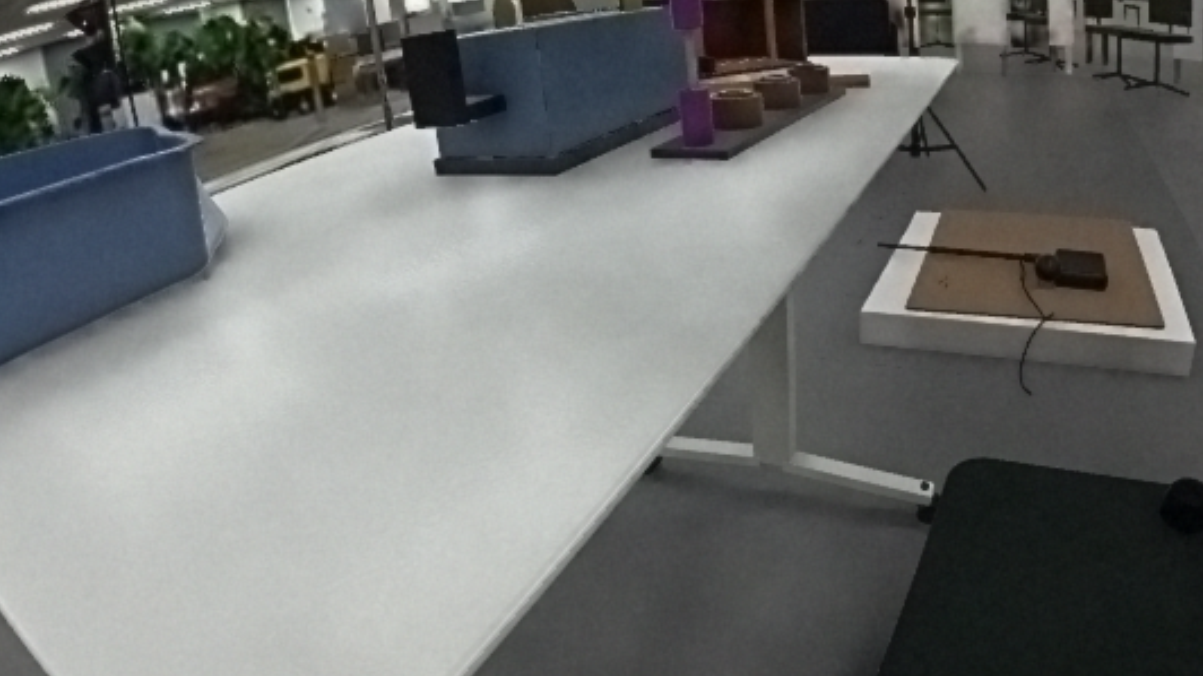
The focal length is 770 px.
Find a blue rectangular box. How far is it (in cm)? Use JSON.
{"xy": [539, 73], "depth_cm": 49.2}
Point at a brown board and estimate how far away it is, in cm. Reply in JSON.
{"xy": [1000, 283], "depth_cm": 190.0}
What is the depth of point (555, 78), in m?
0.505
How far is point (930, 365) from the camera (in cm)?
177.3
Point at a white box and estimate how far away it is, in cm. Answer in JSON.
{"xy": [1082, 349], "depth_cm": 163.9}
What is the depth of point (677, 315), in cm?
28.7
